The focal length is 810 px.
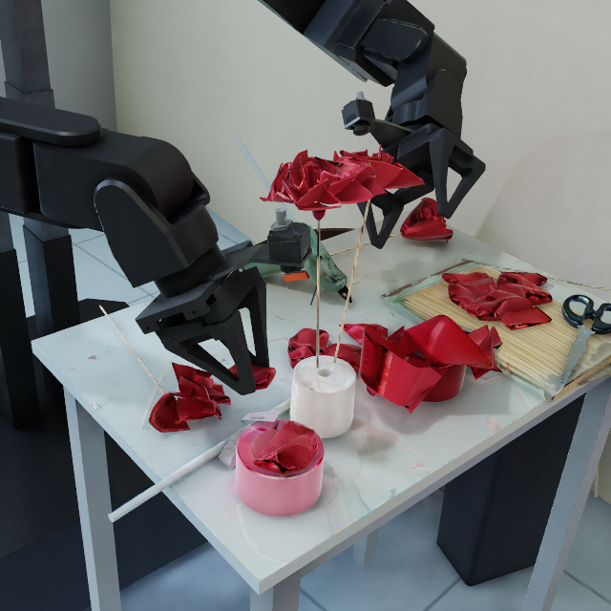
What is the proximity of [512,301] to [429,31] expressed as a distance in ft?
1.083

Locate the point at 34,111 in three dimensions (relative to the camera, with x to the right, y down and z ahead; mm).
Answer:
(-205, -147, 612)

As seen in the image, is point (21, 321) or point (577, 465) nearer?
point (577, 465)

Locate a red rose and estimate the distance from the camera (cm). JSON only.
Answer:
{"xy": [212, 393], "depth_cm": 76.8}

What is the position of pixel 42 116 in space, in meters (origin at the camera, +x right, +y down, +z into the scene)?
(-0.197, -0.141, 0.603)

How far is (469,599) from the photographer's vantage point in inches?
58.09

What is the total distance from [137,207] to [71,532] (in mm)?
864

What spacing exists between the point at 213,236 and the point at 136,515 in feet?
2.894

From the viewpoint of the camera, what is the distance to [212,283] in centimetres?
59.2

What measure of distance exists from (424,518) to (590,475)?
0.629 metres

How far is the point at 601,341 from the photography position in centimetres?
89.3

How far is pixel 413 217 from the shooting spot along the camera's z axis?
108.9cm

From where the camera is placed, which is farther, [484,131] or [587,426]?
[484,131]

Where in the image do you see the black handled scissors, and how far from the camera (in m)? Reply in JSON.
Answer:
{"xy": [579, 348], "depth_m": 0.862}

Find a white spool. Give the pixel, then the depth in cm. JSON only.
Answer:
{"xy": [330, 403], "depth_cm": 73.4}

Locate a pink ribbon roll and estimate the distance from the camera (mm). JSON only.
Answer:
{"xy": [296, 491], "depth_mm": 656}

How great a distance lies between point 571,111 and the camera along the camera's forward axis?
1.532m

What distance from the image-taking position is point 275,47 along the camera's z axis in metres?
2.261

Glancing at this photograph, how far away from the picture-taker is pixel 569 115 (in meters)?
1.538

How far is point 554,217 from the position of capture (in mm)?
1627

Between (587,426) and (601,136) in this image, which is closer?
(587,426)

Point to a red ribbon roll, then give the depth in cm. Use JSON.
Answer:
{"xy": [439, 346], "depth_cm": 76.0}
